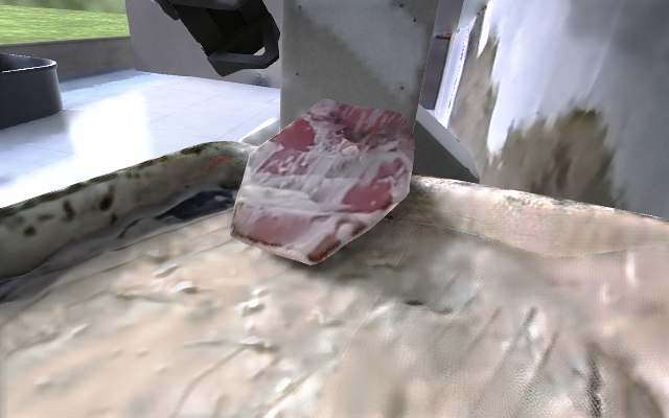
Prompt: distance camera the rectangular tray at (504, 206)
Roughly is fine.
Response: 0.18 m

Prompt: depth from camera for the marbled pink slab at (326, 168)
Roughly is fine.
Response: 0.21 m

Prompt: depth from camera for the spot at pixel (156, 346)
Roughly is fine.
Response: 0.13 m

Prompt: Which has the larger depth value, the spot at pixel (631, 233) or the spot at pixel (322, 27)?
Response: the spot at pixel (322, 27)

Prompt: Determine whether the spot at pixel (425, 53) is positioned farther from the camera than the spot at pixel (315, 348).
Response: yes

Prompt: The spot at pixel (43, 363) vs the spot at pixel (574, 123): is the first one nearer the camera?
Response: yes

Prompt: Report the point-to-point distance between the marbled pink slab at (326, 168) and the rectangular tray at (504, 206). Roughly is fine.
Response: 0.10 m

